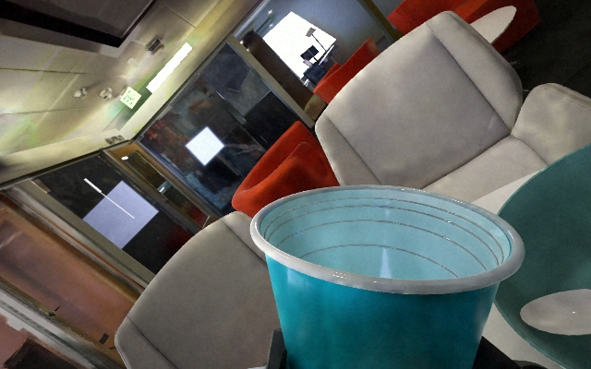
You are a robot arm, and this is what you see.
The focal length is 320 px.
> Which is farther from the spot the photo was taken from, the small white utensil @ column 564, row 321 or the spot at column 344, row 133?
The spot at column 344, row 133
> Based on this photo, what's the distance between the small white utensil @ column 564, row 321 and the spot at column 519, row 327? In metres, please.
0.031 metres
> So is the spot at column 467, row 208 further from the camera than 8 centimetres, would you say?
Yes
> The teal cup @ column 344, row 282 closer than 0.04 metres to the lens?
No
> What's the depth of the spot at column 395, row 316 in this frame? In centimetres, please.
8.5 centimetres
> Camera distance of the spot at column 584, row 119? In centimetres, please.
55.2 centimetres
